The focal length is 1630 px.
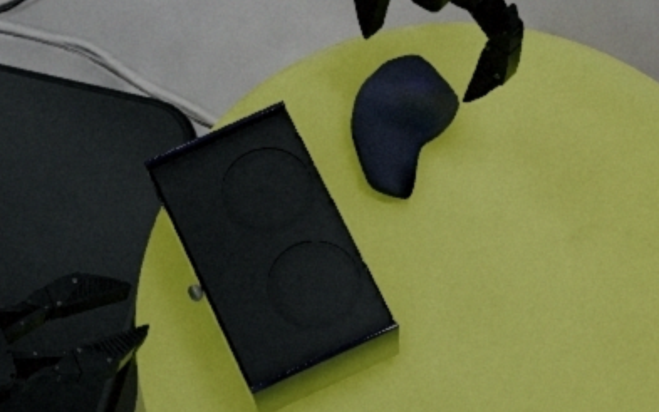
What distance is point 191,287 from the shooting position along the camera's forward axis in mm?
1486

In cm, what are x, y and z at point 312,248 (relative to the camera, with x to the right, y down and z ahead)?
(-1.5, 3.9, 147.2)

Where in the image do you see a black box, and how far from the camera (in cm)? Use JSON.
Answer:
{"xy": [311, 277], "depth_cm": 146.2}

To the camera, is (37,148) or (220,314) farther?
(37,148)

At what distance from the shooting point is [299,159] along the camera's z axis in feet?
4.936

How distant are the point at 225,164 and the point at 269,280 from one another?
0.395 feet

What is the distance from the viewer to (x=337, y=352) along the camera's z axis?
142.0 cm

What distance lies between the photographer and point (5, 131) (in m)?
2.038

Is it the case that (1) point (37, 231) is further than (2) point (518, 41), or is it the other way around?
(1) point (37, 231)

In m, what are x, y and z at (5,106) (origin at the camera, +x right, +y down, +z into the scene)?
(-0.410, -0.126, 2.052)

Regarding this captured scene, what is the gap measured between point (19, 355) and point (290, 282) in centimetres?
24.9

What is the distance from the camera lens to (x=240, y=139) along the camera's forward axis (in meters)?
1.513

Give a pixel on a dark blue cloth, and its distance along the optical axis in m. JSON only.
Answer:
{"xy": [416, 92], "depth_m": 1.539}

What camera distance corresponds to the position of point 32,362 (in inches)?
55.85

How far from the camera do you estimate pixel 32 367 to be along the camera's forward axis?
4.649 ft

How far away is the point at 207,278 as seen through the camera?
1463mm

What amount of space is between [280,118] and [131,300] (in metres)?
0.507

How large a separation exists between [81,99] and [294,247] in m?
0.665

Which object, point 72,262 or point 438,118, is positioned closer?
point 438,118
